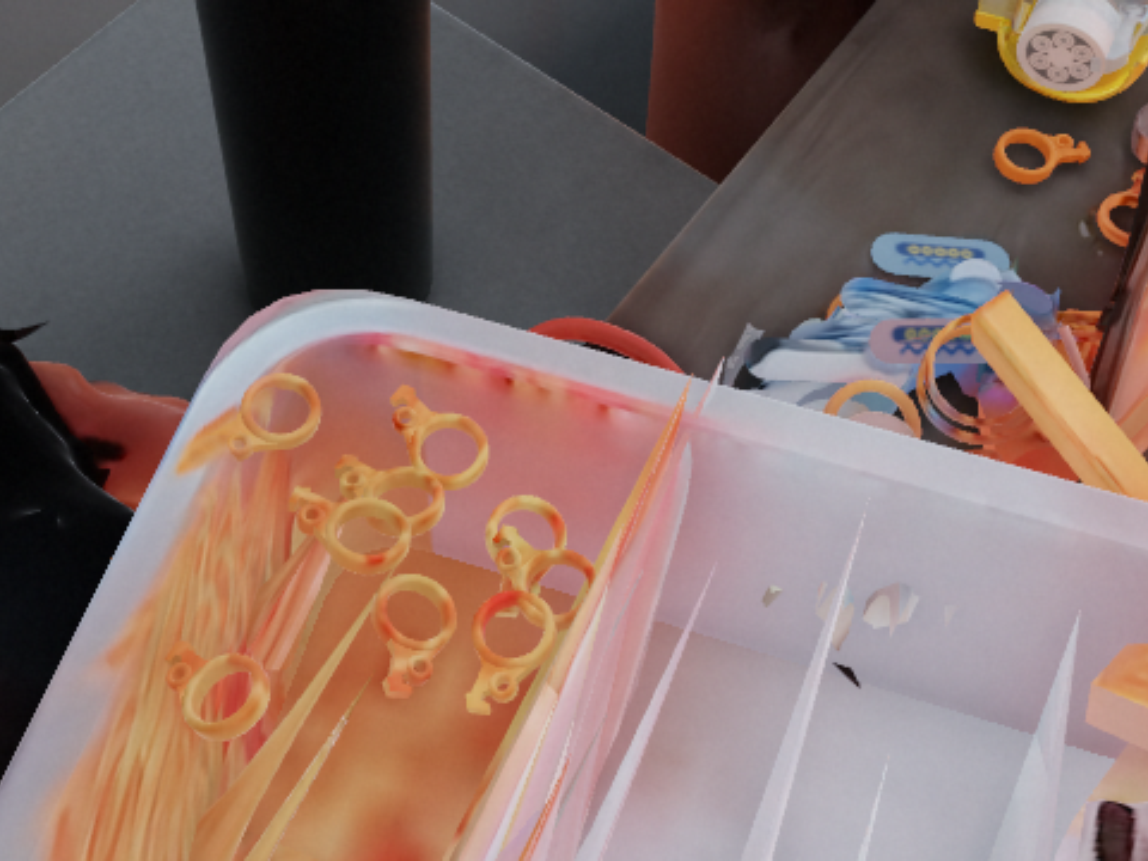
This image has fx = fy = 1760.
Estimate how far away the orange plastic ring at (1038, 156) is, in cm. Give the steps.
Real size ≈ 3.8 cm
Edge pixels: (995, 156), (1090, 156)
Apparent size = 1090 - 995 = 95 px
Depth = focal length * real size / apparent size = 1760 * 3.8 / 95 = 70.4 cm
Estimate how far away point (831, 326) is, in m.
0.63
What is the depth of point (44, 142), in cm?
125.2
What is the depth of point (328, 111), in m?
0.97
